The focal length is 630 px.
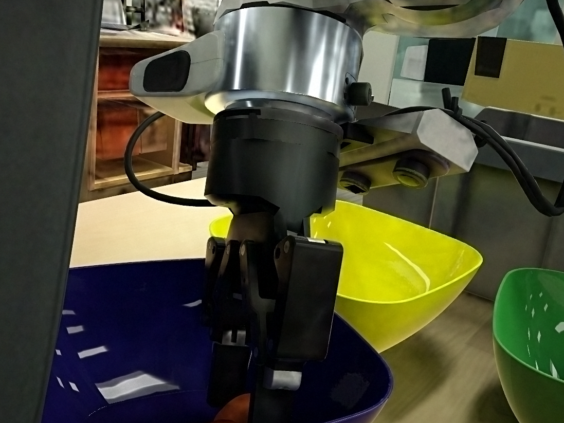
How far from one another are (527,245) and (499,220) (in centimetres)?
3.6

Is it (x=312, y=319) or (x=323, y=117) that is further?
(x=323, y=117)

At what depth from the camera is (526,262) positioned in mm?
625

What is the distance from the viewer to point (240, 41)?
334mm

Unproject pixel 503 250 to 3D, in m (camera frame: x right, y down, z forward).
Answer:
(0.224, 0.039, 0.635)

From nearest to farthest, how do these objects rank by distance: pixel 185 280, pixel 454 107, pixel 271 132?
pixel 271 132
pixel 454 107
pixel 185 280

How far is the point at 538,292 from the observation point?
1.714 feet

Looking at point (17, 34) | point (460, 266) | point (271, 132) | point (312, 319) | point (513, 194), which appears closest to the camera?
point (17, 34)

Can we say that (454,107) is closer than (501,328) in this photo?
Yes

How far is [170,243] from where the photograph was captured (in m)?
0.70

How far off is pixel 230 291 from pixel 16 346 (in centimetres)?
17.5

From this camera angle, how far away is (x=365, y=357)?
0.36 m

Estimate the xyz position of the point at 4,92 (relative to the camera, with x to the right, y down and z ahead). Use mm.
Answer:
(-90, -39, 205)

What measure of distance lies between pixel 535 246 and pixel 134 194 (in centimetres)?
50.7

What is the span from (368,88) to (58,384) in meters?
0.26

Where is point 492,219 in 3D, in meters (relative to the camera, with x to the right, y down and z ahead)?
(0.212, 0.008, 0.633)

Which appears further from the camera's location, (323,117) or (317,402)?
(317,402)

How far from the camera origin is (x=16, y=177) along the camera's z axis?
21.1cm

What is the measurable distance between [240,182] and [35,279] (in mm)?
133

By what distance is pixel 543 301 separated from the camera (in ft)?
1.71

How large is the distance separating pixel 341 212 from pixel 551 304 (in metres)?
0.22

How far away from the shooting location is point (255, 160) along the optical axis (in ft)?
1.08

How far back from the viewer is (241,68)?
331mm
